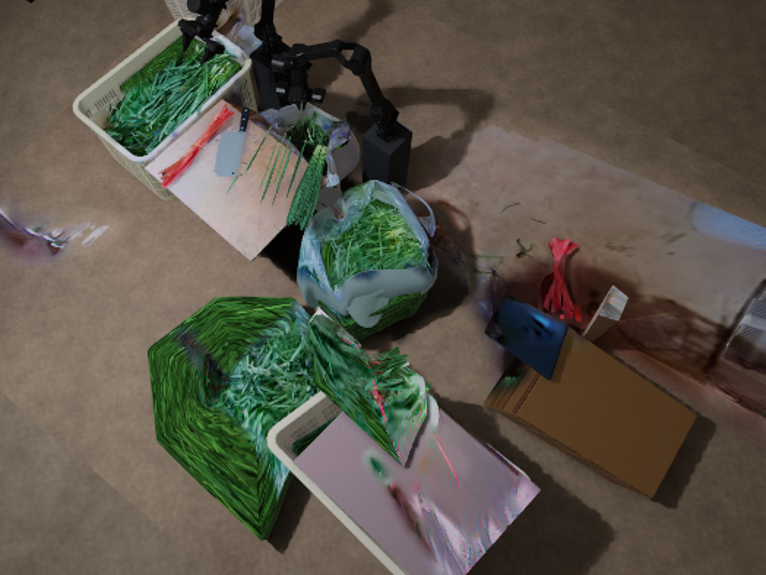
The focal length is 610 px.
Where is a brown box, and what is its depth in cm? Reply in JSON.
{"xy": [627, 423], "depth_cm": 222.0}
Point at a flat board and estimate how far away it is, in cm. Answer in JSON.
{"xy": [474, 505], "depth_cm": 188.0}
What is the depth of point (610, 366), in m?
2.296
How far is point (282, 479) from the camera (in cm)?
214.9
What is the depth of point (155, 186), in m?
2.647
